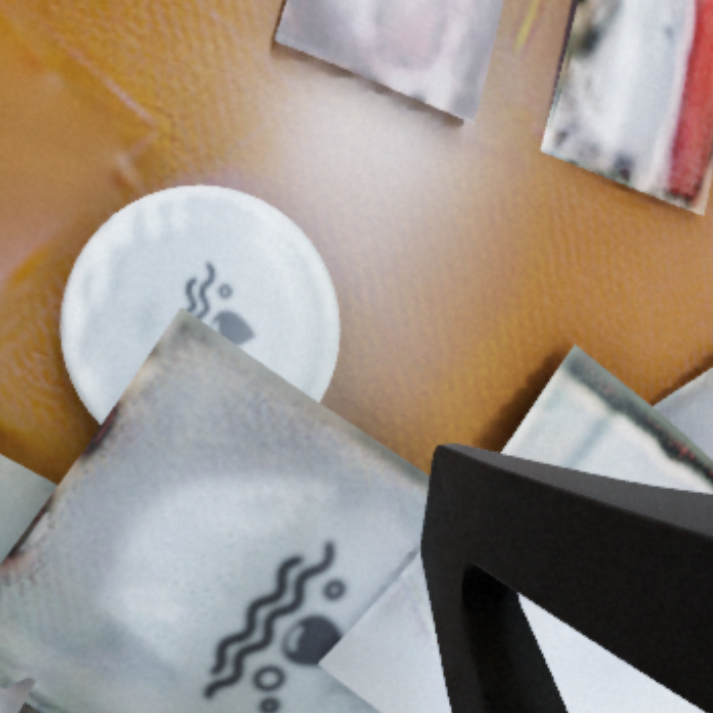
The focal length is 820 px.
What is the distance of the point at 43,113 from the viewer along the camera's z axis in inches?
4.66

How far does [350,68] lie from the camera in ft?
0.399

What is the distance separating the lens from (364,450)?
129mm

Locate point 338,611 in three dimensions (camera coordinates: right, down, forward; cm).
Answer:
(-0.2, 4.1, 12.8)

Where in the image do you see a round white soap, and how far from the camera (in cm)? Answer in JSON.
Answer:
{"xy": [113, 319], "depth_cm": 11.8}

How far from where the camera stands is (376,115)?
128 millimetres

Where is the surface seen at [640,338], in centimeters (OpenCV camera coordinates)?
(5.2, -0.2, 14.3)

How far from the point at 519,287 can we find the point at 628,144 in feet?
0.101

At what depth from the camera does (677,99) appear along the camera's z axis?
0.130 meters

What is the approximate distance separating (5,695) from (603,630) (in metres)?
0.110

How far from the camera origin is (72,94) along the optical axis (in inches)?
4.67

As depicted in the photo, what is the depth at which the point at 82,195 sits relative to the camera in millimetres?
122

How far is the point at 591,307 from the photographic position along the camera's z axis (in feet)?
0.459
